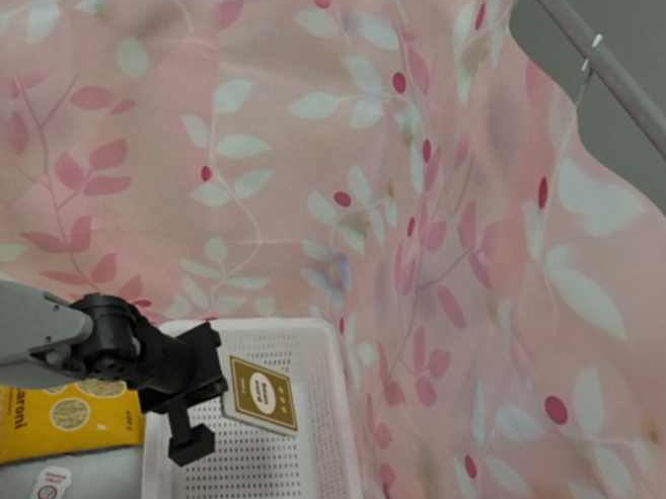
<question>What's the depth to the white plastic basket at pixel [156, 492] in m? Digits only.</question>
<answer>1.032</answer>
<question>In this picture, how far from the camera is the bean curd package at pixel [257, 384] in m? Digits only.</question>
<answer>1.061</answer>
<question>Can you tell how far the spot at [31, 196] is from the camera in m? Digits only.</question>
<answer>1.089</answer>
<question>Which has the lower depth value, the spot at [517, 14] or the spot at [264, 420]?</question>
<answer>spot at [264, 420]</answer>
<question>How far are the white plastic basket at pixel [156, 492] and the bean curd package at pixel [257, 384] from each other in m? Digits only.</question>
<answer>0.173</answer>
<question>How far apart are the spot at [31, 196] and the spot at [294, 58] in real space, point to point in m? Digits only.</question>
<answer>0.373</answer>
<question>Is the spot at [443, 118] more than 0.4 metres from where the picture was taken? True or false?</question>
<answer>True.</answer>
